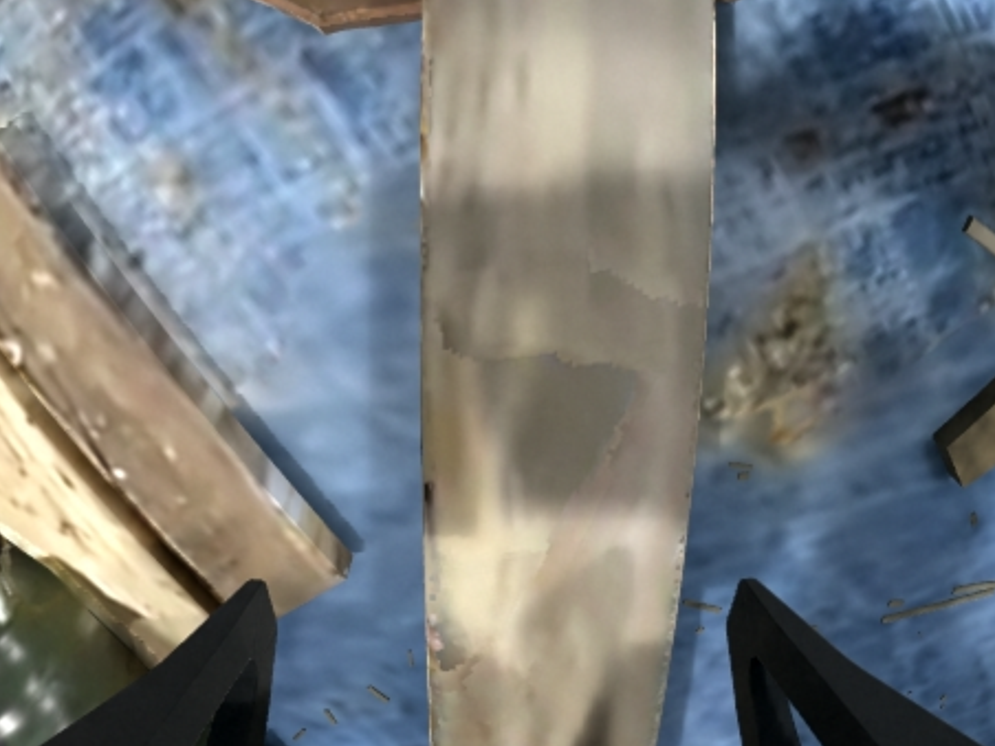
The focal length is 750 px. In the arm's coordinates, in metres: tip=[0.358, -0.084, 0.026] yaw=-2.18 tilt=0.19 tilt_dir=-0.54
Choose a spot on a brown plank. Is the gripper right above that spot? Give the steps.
Brown plank: at (71, 300)
Going straight down, the gripper lands at: (502, 498)
Gap right in the image ≈ -0.129 m
Gap up in the image ≈ 0.039 m
Image right, in the arm's axes = (cos(yaw), sin(yaw)) = (cos(-2.18), sin(-2.18)) = (-0.572, -0.820)
Image up, in the arm's axes = (-sin(yaw), cos(yaw)) = (0.820, -0.572)
Move = gap right × image right + gap up × image up = -0.129 × (-0.572, -0.820) + 0.039 × (0.820, -0.572) = (0.106, 0.083) m
Target = tip + move = (0.358, -0.084) + (0.106, 0.083) = (0.464, -0.001) m
Distance to move = √(0.106² + 0.083²) = 0.135 m
Lined up (within 0.02 m)? 0.135 ≥ 0.02, so no
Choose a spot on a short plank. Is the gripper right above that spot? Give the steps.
Short plank: at (18, 491)
Going straight down, the gripper lands at: (502, 498)
Gap right in the image ≈ -0.162 m
Gap up in the image ≈ -0.024 m
Image right, in the arm's axes = (cos(yaw), sin(yaw)) = (cos(-2.18), sin(-2.18)) = (-0.572, -0.820)
Image up, in the arm's axes = (-sin(yaw), cos(yaw)) = (0.820, -0.572)
Move = gap right × image right + gap up × image up = -0.162 × (-0.572, -0.820) + (-0.024) × (0.820, -0.572) = (0.073, 0.147) m
Target = tip + move = (0.358, -0.084) + (0.073, 0.147) = (0.431, 0.063) m
Distance to move = √(0.073² + 0.147²) = 0.164 m
Lined up (within 0.02 m)? 0.164 ≥ 0.02, so no
